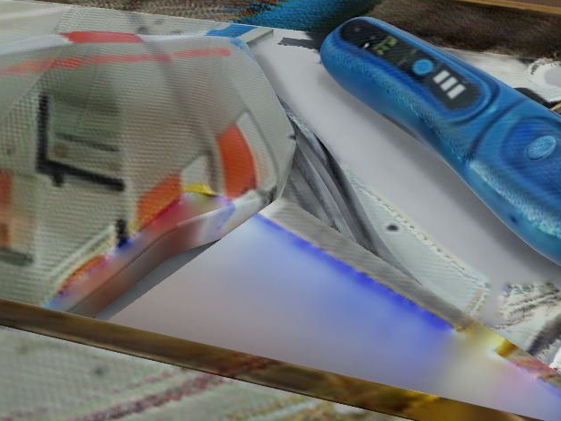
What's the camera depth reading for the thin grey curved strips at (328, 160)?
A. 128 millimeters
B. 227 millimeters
B
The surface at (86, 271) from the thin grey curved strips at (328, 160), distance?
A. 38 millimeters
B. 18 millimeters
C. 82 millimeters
C
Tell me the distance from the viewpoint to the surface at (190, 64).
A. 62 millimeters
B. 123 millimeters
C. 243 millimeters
C
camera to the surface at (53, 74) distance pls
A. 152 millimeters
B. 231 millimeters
B
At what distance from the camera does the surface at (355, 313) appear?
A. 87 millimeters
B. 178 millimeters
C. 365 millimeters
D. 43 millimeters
B
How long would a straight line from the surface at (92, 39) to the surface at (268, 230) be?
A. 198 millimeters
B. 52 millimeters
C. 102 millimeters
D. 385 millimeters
C
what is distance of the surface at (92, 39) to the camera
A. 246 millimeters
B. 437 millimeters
A
